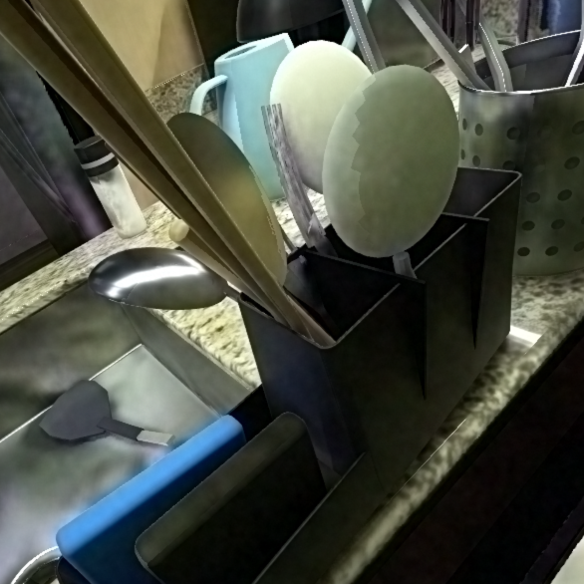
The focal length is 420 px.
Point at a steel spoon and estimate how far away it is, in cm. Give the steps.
Location: (159, 284)
Endpoints: (90, 272), (228, 284)
Span in pixels = sqrt((228 - 90)**2 + (284 - 272)**2) = 139 px
Actual span ~ 6.7 cm
Depth = focal length * actual span / span in pixels = 420 * 6.7 / 139 = 20.2 cm
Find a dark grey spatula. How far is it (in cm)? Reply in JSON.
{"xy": [71, 422], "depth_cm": 57.4}
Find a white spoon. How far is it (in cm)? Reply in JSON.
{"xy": [401, 139], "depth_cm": 14.9}
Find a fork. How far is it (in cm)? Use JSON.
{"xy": [291, 190], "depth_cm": 21.5}
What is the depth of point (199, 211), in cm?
10.9
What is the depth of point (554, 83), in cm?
32.9
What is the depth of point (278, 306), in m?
0.162
